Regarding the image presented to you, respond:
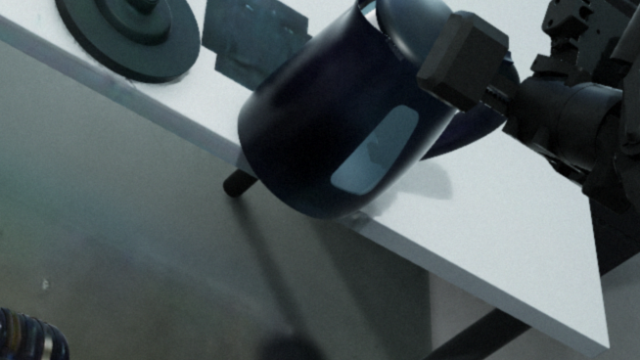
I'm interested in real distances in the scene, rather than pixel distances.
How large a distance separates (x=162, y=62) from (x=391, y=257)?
1.424 m

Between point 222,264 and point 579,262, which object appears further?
point 222,264

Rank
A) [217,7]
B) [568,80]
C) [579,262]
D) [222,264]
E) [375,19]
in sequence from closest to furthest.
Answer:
1. [568,80]
2. [375,19]
3. [217,7]
4. [579,262]
5. [222,264]

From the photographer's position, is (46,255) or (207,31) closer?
(207,31)

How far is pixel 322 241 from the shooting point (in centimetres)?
246.5

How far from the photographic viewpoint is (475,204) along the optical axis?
1436 millimetres

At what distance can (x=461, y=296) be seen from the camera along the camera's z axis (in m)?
2.650

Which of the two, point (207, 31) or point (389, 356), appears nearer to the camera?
point (207, 31)

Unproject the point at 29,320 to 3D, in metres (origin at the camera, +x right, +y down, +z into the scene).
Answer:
(-0.271, 0.131, 1.234)

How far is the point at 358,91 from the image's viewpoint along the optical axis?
3.747 feet

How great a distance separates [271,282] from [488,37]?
1.446 meters

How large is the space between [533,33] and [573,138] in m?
0.909

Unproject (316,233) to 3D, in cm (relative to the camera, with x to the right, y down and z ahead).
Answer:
(-0.6, 9.9, 246.6)

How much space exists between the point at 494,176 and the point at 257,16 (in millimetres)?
335

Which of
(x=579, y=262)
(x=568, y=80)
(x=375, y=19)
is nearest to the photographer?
(x=568, y=80)

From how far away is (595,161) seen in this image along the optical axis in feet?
2.778

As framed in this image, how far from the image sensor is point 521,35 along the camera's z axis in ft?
5.647

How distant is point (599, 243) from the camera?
2721 mm

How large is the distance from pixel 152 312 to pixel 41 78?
0.447 meters

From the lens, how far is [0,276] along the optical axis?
1.945 metres

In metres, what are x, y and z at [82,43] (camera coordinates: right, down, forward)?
(-0.208, -0.120, 1.161)

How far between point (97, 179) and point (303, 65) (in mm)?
1059

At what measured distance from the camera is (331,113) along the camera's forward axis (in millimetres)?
1161
